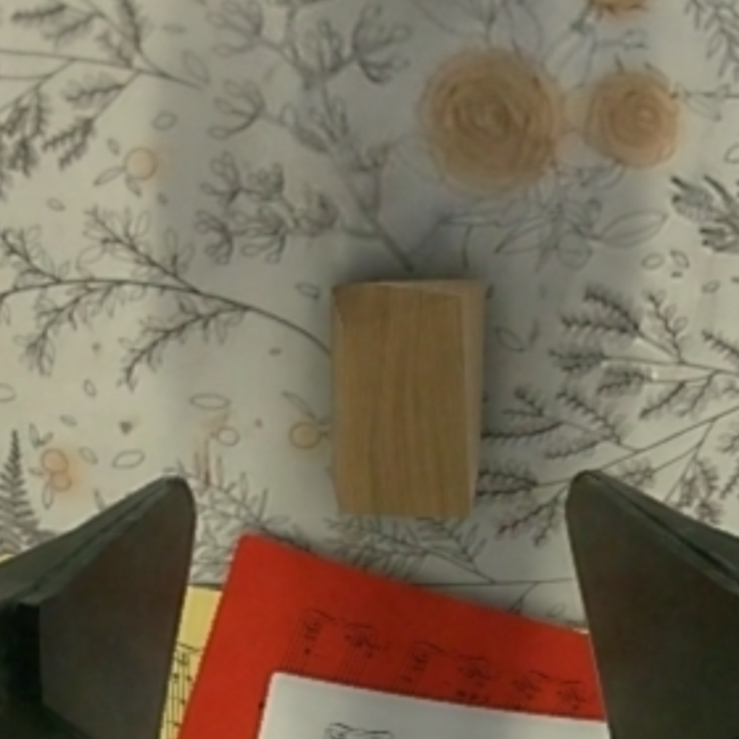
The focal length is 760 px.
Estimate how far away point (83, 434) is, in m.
0.217
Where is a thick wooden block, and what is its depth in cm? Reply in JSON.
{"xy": [423, 428], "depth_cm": 19.1}
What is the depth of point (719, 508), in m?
0.223
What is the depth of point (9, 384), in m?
0.213
